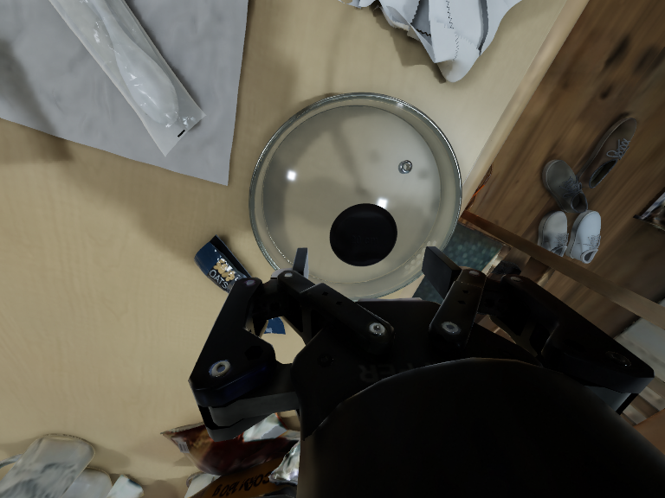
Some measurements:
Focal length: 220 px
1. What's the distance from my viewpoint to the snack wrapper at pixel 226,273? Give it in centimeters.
That's 25.5cm.
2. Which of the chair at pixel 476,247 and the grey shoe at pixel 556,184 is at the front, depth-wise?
The chair, I think.
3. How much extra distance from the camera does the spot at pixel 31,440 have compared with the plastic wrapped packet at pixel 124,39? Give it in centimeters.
It's 27.0cm deeper.
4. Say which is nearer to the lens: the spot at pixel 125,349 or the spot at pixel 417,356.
I'd say the spot at pixel 417,356.
